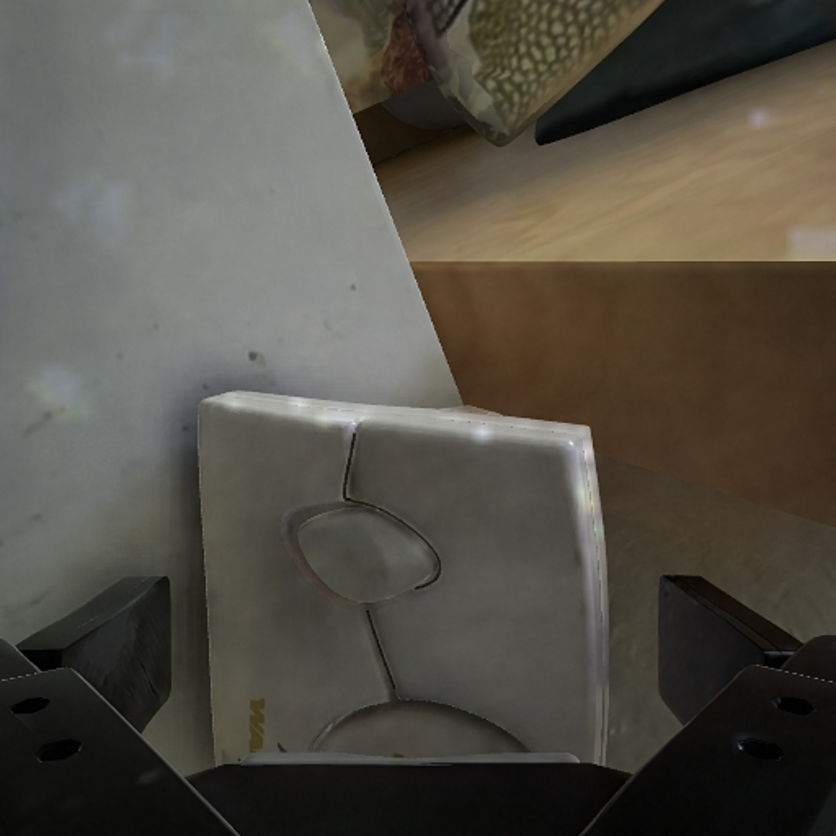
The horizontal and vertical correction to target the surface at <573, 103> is 3.0 inches right and 7.0 inches up.
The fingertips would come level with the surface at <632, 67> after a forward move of 8.3 inches.
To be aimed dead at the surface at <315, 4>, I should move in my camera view up.
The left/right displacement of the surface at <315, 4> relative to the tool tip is 1.9 inches left.
